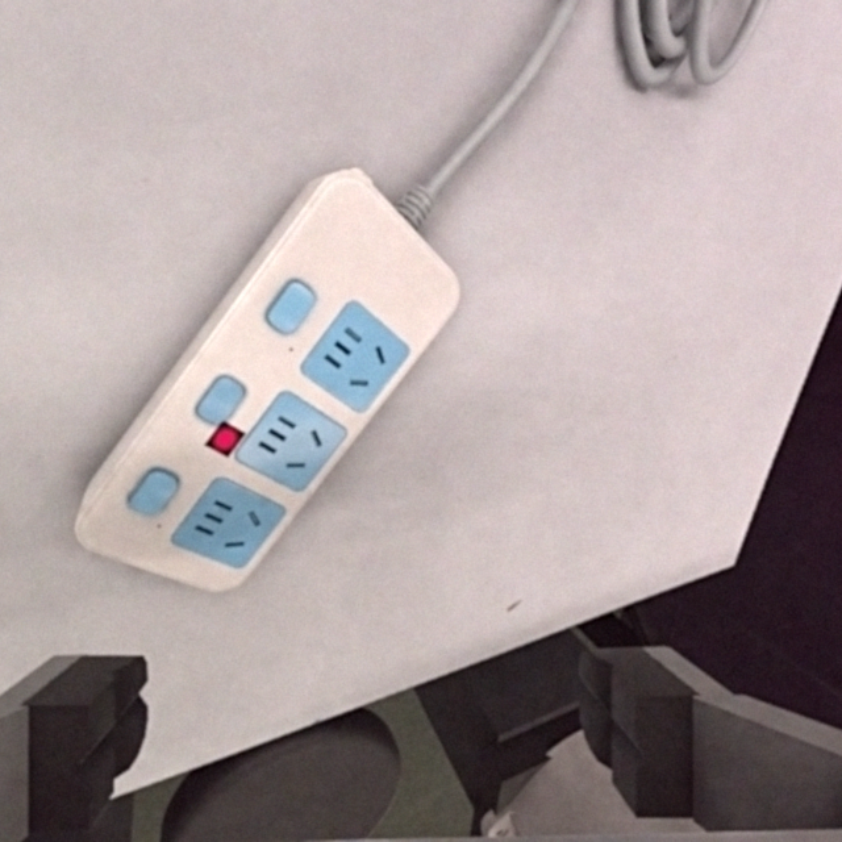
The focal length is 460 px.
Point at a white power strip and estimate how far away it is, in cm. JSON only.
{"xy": [215, 425], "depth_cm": 16.9}
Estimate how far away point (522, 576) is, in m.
0.319
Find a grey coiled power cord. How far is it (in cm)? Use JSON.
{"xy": [697, 34], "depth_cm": 19.4}
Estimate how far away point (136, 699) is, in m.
0.081
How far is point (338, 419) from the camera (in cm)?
18.6
